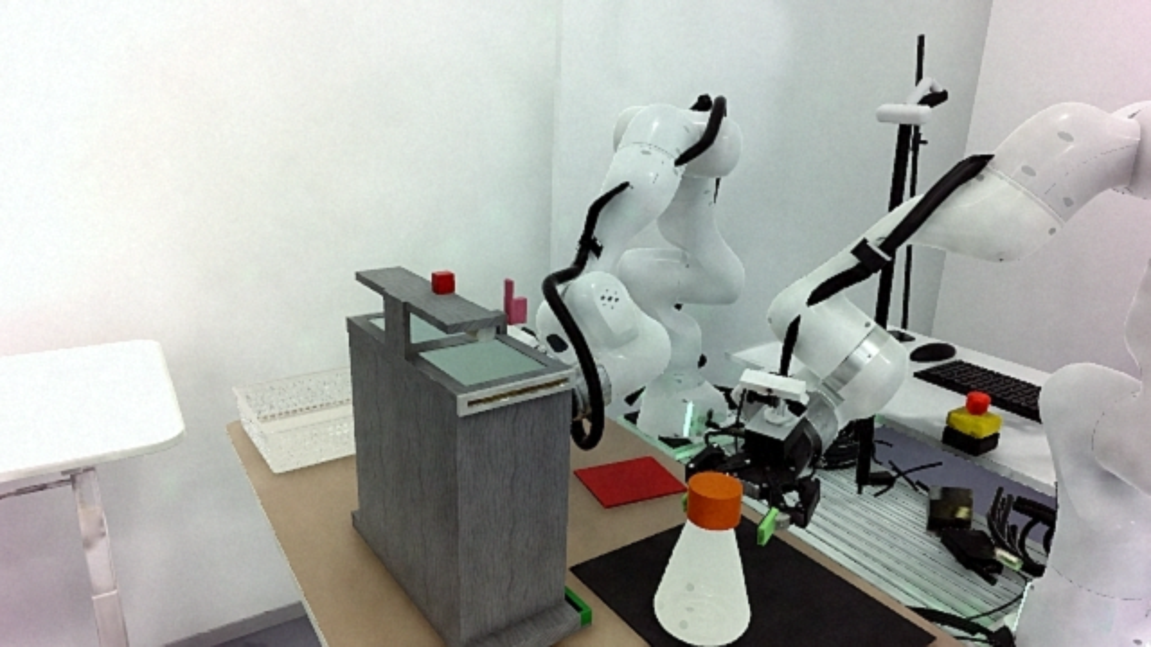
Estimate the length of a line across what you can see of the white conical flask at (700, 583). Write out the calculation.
True size ≈ 8.9 cm
Opposite edges: (663, 576), (745, 593)
Size in pixels = √((745 − 663)² + (593 − 576)²) = 84 px
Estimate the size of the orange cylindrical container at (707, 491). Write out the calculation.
True size ≈ 6.3 cm
Opposite edges: (714, 473), (714, 530)
Size in pixels = 530 − 473 = 57 px
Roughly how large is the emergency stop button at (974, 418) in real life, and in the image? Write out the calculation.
True size ≈ 11.6 cm
Opposite edges: (966, 452), (981, 392)
Size in pixels = √((981 − 966)² + (452 − 392)²) = 62 px
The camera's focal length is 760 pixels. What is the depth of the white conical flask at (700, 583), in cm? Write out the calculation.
Distance from the camera = focal length × true size / size in pixels = 760 × 8.9 / 84 = 80.5 cm
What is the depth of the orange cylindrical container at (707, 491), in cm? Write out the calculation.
Distance from the camera = focal length × true size / size in pixels = 760 × 6.3 / 57 = 84.0 cm
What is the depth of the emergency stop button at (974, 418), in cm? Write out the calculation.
Distance from the camera = focal length × true size / size in pixels = 760 × 11.6 / 62 = 142.2 cm
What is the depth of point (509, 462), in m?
0.754
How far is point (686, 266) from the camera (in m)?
1.491
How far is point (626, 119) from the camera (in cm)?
129.0
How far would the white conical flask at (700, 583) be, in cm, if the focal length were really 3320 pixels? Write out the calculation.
Distance from the camera = focal length × true size / size in pixels = 3320 × 8.9 / 84 = 351.8 cm
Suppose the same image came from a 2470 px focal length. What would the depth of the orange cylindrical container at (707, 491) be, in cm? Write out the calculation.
Distance from the camera = focal length × true size / size in pixels = 2470 × 6.3 / 57 = 273.0 cm
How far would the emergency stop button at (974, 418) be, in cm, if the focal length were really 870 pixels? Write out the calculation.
Distance from the camera = focal length × true size / size in pixels = 870 × 11.6 / 62 = 162.8 cm
